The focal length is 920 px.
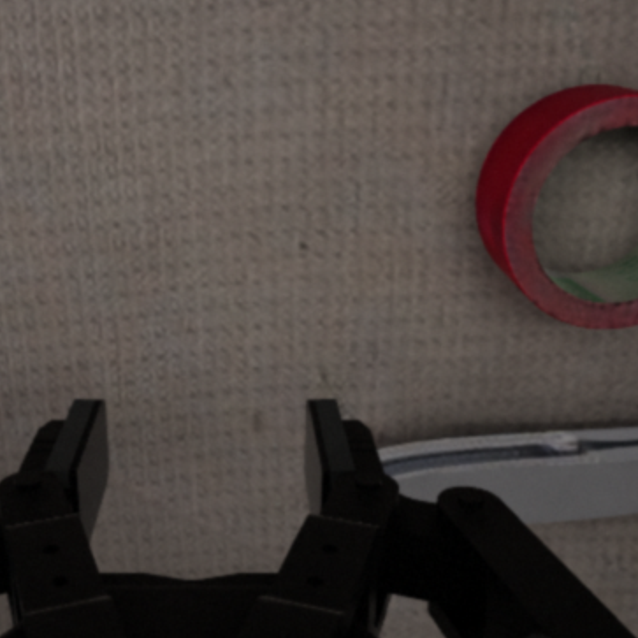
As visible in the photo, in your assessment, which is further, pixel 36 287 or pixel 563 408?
pixel 563 408

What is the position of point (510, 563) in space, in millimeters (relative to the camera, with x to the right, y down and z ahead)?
(31, 40, 154)

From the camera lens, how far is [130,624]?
0.136 meters

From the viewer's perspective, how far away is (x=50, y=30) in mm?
391

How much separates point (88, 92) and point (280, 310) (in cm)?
13.3

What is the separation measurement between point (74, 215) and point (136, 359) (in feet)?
0.250

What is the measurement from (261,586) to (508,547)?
0.043m

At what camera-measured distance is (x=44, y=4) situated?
0.387m

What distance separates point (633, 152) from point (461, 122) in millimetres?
81

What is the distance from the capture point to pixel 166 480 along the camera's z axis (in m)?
0.467

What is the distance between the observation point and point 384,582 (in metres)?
0.175

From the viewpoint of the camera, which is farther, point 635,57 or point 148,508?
point 148,508

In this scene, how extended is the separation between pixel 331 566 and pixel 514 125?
0.312m

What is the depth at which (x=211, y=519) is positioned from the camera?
477 mm

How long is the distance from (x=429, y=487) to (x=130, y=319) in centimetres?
16.5

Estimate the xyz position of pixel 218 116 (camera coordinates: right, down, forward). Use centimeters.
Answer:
(-4.5, -9.0, 41.0)

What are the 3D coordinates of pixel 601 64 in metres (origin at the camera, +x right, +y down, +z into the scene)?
(0.123, -0.112, 0.420)

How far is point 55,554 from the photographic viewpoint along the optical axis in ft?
0.463

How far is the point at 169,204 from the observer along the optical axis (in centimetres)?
42.1

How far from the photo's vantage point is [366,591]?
15.3cm

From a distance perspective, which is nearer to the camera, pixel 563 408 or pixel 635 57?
pixel 635 57
